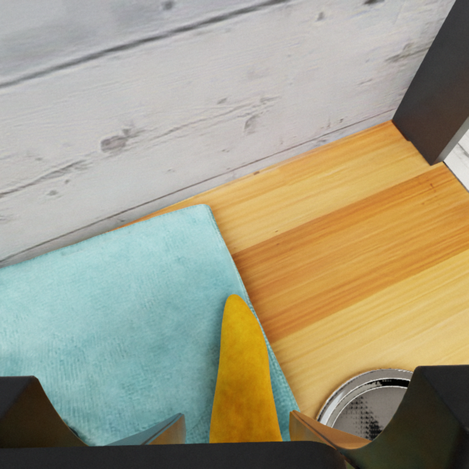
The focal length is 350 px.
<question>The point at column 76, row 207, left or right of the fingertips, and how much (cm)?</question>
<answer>9.3 centimetres to the left</answer>
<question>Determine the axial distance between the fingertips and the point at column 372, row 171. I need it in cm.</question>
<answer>14.2 centimetres</answer>
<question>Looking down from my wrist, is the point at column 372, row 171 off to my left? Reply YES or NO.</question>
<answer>NO</answer>
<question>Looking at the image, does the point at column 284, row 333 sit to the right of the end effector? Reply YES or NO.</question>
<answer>YES</answer>
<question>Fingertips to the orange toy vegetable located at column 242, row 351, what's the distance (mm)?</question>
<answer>31 millimetres</answer>
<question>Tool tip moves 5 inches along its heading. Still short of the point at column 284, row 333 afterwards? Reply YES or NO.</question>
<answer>NO</answer>
